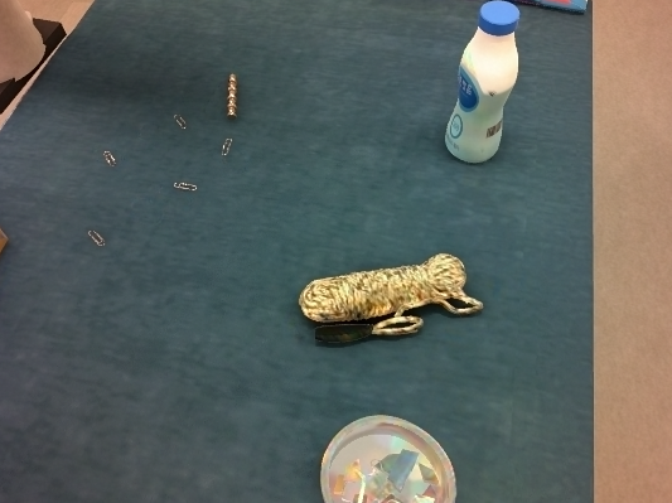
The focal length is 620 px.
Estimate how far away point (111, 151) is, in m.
0.772
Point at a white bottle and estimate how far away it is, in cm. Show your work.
Location: (491, 54)
Endpoints: (459, 90), (506, 100)
Size in pixels = √((506 − 459)² + (100 − 90)²) = 48 px
Real size ≈ 5.3 cm
Distance = focal length × real size ÷ size in pixels = 620 × 5.3 ÷ 48 = 68.5 cm
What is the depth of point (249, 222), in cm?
70.6
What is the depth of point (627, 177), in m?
1.698
